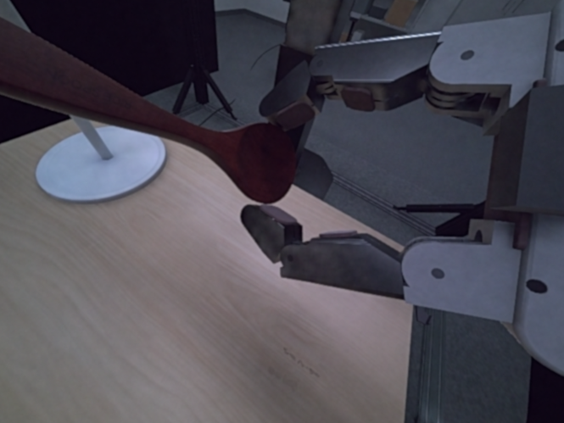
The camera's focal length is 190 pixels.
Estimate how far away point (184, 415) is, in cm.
20.2
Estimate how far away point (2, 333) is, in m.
0.22
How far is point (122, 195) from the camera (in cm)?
33.9
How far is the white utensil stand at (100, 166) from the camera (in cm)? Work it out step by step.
Real span ≈ 20.9 cm
Opposite edges: (45, 153), (154, 179)
Apparent span = √((154 − 45)² + (179 − 153)²) = 112 px
Depth = focal length × real span ÷ apparent span = 190 × 20.9 ÷ 112 = 35.5 cm
